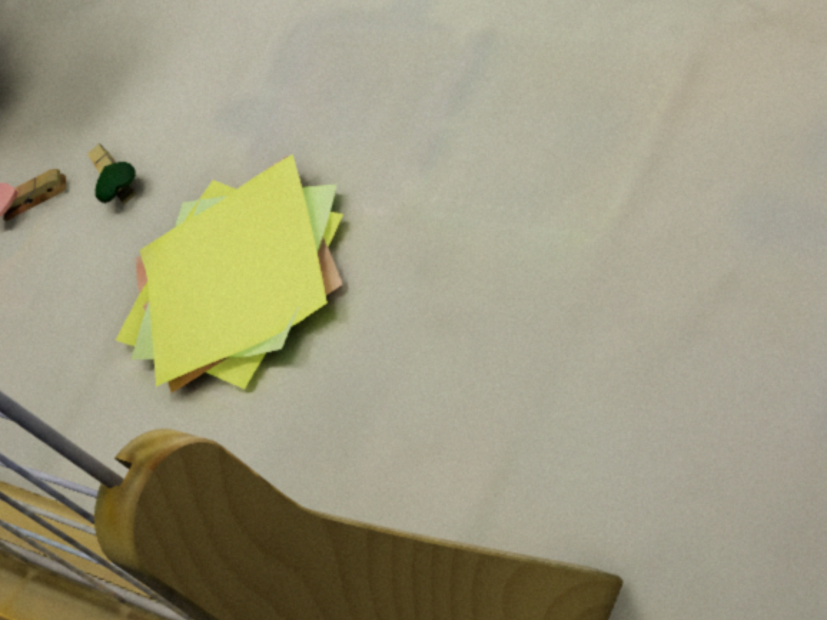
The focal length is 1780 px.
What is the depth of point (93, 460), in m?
0.387
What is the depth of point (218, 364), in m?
0.677
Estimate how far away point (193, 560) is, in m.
0.401
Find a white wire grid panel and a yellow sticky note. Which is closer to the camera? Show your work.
White wire grid panel: pixel (56, 440), depth ≈ 37.8 cm
Yellow sticky note: pixel (198, 285), depth ≈ 69.9 cm
Depths: 37.8 < 69.9
Closer: white wire grid panel
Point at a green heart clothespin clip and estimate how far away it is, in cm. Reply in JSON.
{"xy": [119, 179], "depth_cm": 75.7}
